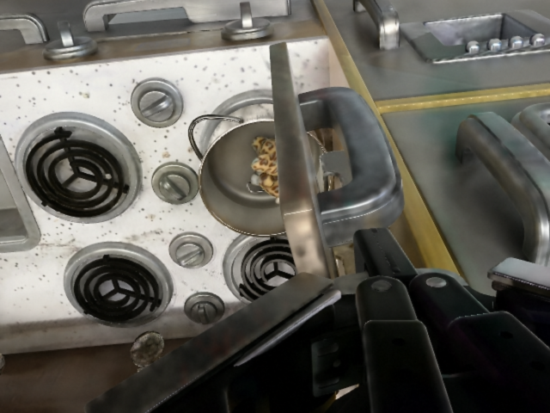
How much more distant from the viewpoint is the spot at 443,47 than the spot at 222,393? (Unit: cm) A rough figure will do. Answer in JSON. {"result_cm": 37}
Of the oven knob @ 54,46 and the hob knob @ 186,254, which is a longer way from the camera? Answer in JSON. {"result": "hob knob"}
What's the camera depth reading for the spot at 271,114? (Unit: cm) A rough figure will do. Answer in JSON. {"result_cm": 49}
